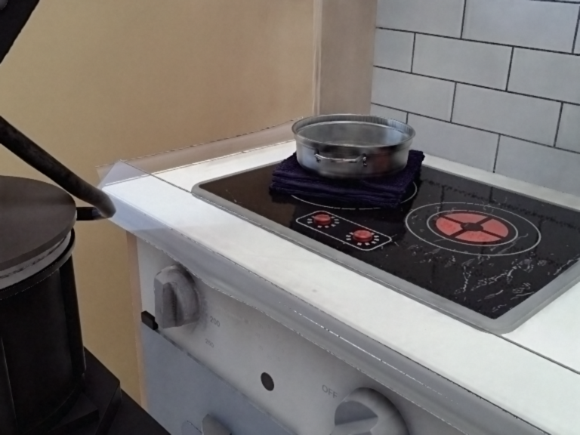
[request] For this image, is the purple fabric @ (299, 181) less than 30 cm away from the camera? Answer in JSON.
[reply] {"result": false}
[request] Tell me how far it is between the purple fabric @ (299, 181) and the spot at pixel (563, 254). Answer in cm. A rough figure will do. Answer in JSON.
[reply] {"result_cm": 20}
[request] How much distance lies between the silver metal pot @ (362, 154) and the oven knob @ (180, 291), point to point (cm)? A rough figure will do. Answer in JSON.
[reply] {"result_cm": 16}
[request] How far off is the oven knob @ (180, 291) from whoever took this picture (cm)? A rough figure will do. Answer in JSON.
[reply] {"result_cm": 46}
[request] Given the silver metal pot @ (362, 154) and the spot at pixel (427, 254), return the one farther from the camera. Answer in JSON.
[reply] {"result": "silver metal pot @ (362, 154)"}
